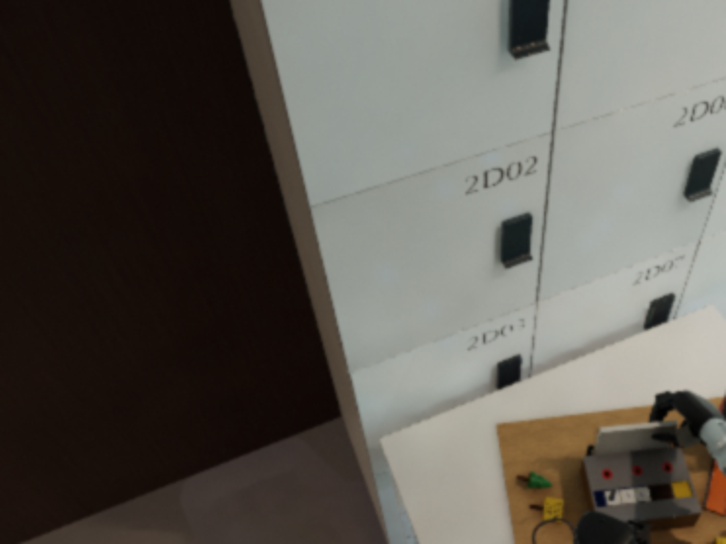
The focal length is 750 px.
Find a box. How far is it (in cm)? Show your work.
Position in the image: (625, 468)
Opposite edges: (583, 488), (694, 488)
Apparent span = 694 - 583 = 111 px
Actual span ~ 19.8 cm
Distance from the camera = focal length * actual span / apparent span = 750 * 19.8 / 111 = 133.8 cm
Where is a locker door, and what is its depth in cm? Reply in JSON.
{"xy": [640, 181], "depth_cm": 131.9}
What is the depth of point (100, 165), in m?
1.39
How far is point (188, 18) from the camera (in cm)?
126.9
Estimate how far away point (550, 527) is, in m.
1.36
